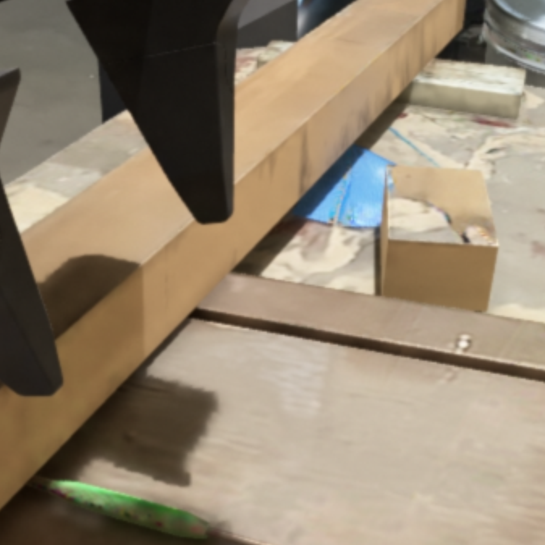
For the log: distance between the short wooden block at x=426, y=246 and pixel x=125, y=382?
15.5 cm
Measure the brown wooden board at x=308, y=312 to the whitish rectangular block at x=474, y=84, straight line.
Close to 32.6 cm.
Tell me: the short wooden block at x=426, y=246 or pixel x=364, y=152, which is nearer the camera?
The short wooden block at x=426, y=246 is in front.
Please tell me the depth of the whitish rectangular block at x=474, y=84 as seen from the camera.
Looks like 67.0 cm.
